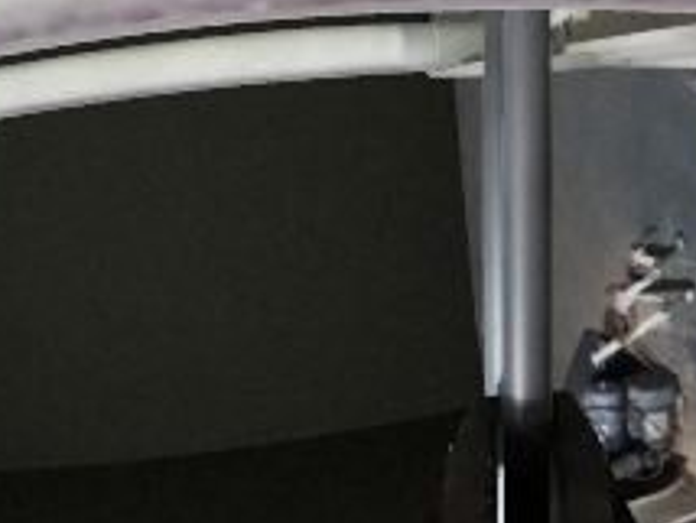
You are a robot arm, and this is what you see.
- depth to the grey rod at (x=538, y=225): 0.107 m
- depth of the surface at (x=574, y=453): 0.099 m
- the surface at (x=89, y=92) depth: 0.187 m
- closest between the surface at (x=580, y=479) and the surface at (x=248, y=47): the surface at (x=580, y=479)
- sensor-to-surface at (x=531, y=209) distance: 0.107 m
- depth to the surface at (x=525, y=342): 0.107 m
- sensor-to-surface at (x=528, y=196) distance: 0.107 m
